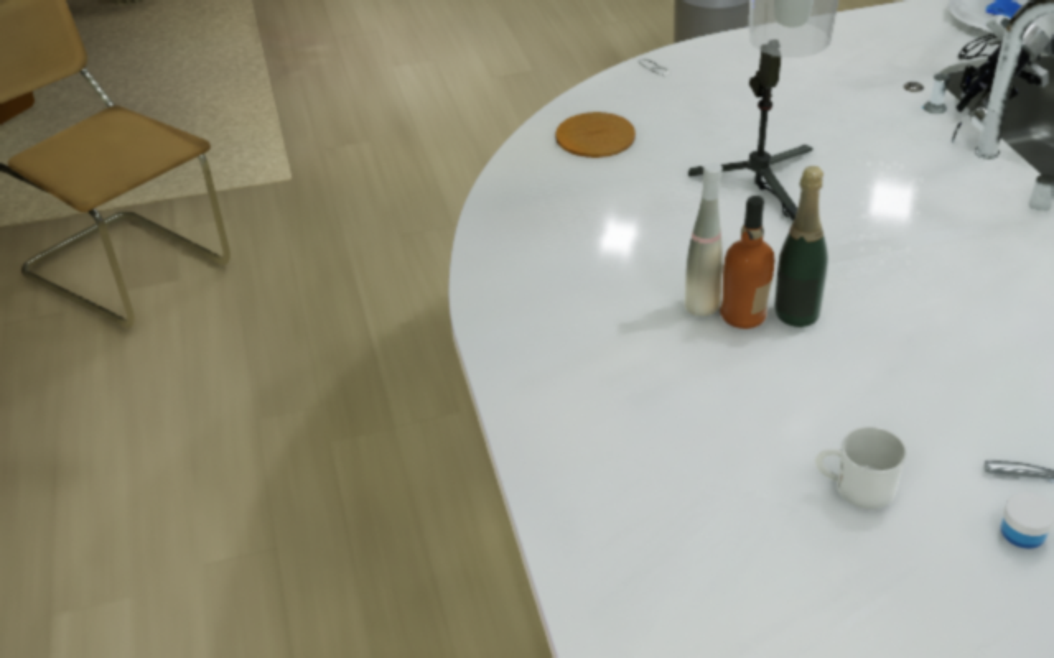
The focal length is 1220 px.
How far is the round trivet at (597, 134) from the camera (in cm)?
273.0
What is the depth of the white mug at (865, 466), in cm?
187.6
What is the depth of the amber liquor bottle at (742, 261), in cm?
214.1
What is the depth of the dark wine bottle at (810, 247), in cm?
209.5
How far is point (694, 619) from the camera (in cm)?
174.0
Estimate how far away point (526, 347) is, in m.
2.21
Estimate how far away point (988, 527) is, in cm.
184.6
